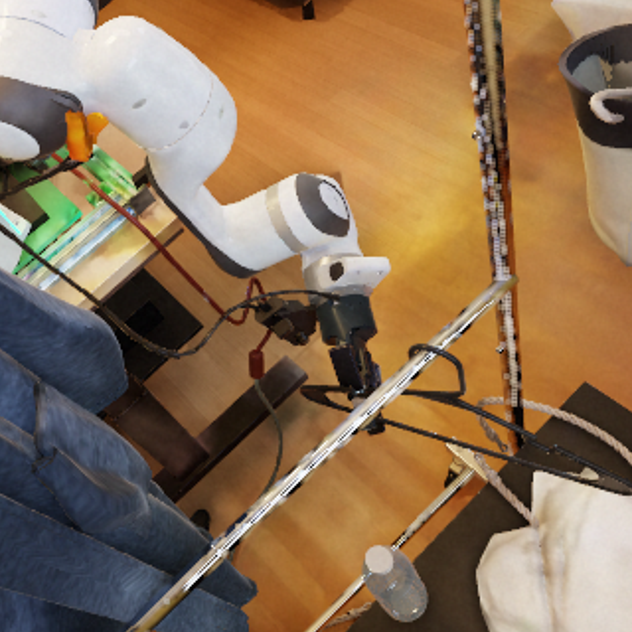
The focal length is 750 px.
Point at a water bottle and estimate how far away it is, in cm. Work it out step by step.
Position in the image: (380, 565)
Edges: (375, 598), (414, 566)
Span in the image = √((414 - 375)² + (598 - 566)²) = 50 px
True span ≈ 5.9 cm
Distance from the camera = focal length · true span / span in the image = 750 · 5.9 / 50 = 88.5 cm
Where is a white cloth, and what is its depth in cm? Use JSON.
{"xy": [601, 577], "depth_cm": 89.4}
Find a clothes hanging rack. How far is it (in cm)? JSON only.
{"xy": [482, 0], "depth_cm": 48.7}
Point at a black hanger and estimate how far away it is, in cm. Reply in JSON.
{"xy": [627, 486], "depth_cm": 79.5}
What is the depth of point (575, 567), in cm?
90.9
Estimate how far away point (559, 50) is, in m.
2.056
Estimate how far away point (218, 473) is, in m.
1.696
